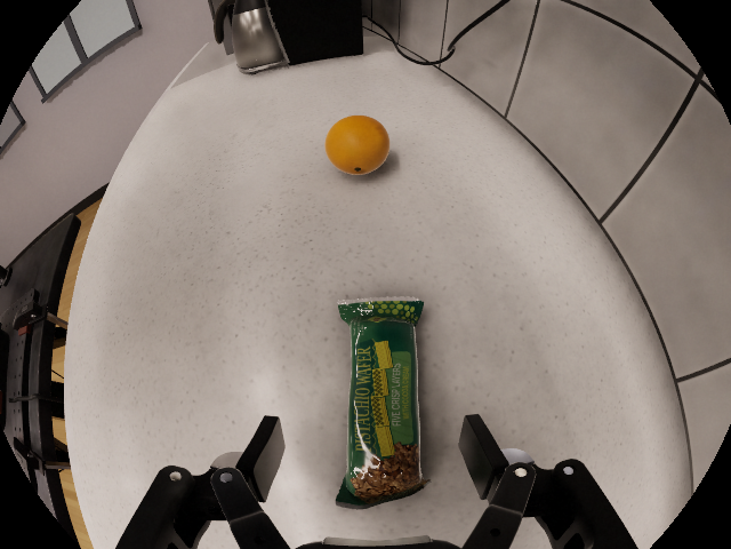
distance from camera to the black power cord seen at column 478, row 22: 188 millimeters
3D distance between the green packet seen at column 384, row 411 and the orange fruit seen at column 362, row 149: 195 millimeters
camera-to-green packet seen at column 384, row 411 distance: 134 millimeters
